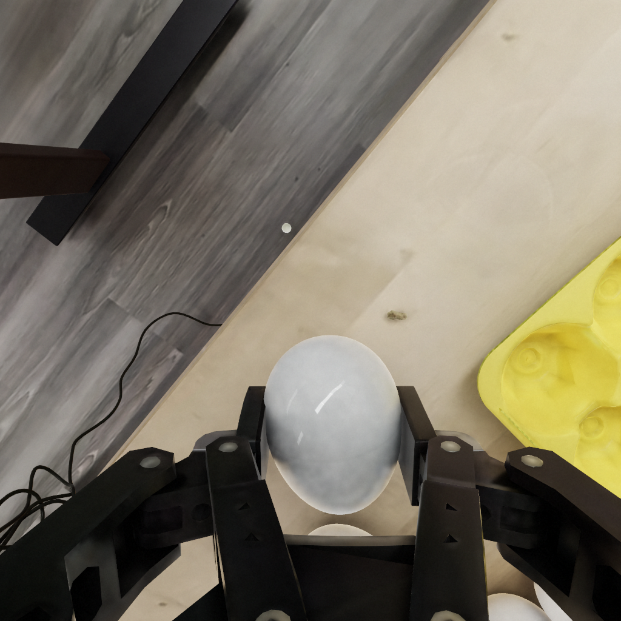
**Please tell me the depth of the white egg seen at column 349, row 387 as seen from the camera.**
13.7 centimeters

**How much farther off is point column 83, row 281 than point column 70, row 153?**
31.5 centimeters

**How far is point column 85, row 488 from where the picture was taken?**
10.7 centimeters

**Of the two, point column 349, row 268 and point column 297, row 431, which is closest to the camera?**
point column 297, row 431

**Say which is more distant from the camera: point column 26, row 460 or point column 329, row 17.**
point column 26, row 460

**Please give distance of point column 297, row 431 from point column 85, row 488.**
5.6 centimeters

